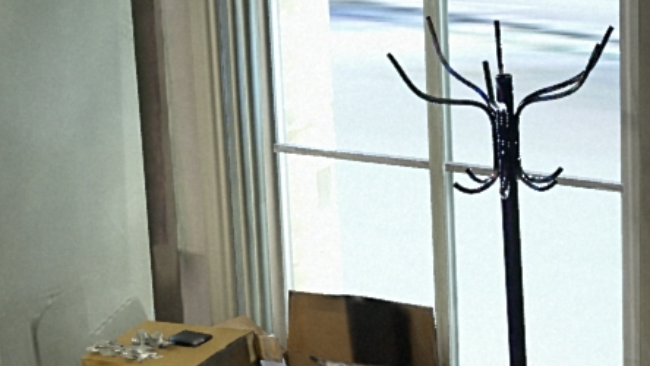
How far does the open carton at pixel (387,360) lie from the point of view of this shot?
=> Roughly 4.73 m
Tell me how far into the scene the coat stand at pixel (504,111) sits, measured from the camera.
=> Roughly 4.07 m
How far away from the viewer does the point at (312,309) sit?
=> Roughly 4.80 m
Quick one: depth of the point at (125,138)?
=> Roughly 4.87 m
